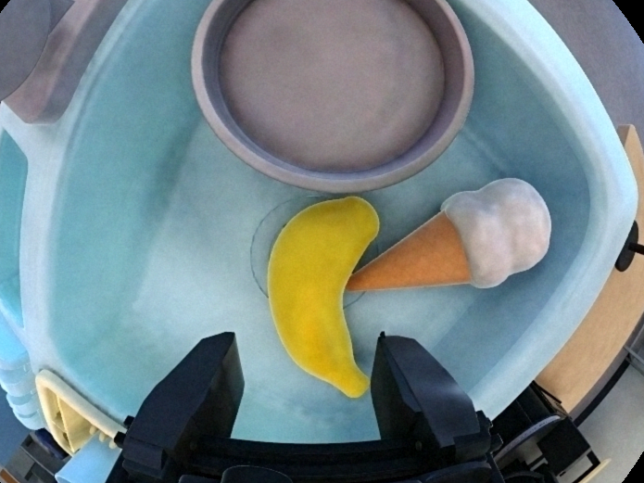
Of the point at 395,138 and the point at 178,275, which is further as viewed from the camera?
the point at 178,275

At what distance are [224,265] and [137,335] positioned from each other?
0.240 ft

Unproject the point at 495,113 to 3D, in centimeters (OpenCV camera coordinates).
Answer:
(7.0, -5.1, 8.4)

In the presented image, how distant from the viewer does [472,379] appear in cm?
9.2

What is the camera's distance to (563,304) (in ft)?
0.24

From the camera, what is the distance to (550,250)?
0.09 metres

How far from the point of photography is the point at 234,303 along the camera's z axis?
0.13 metres

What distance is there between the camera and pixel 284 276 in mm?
95

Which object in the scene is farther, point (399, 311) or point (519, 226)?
point (399, 311)

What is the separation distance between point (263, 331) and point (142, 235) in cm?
7.9

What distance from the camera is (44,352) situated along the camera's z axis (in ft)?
0.24

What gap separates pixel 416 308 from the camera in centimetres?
13.1

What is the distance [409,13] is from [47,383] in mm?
210

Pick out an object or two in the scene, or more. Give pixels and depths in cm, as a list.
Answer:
- yellow dish rack [80, 418]: 9.7 cm
- yellow banana [313, 293]: 9.4 cm
- ice cream cone [511, 242]: 7.8 cm

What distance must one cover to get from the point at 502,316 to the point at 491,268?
0.04 meters

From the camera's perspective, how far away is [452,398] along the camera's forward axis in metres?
0.05

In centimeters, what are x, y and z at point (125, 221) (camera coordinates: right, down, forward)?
(-8.9, -1.0, 9.9)

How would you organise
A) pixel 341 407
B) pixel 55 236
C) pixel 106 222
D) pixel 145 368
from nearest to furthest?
pixel 55 236
pixel 106 222
pixel 145 368
pixel 341 407
